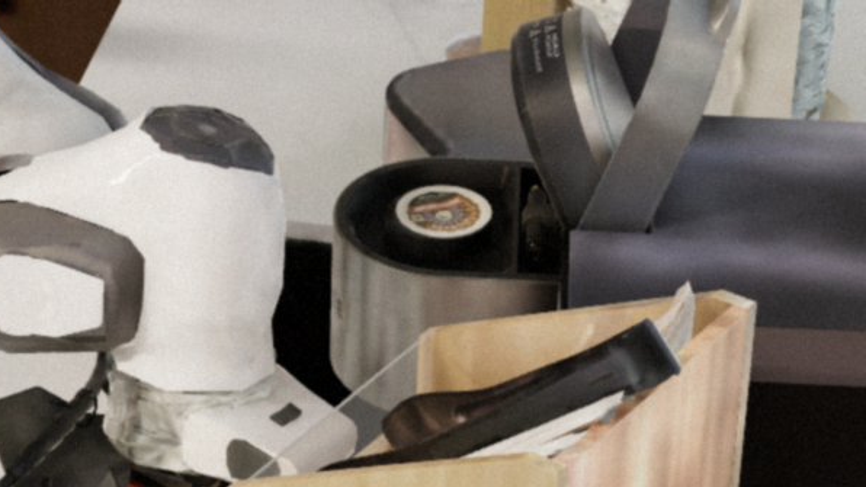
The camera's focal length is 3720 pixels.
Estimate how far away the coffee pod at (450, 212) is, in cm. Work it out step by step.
True span ≈ 4.9 cm
Opposite edges: (397, 212), (490, 212)
Span in pixels = 490 - 397 = 93 px
Depth = focal length · true span / span in pixels = 3720 · 4.9 / 93 = 196.0 cm
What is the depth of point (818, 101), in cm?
253.4
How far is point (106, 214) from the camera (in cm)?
186.5
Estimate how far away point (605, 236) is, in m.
1.876
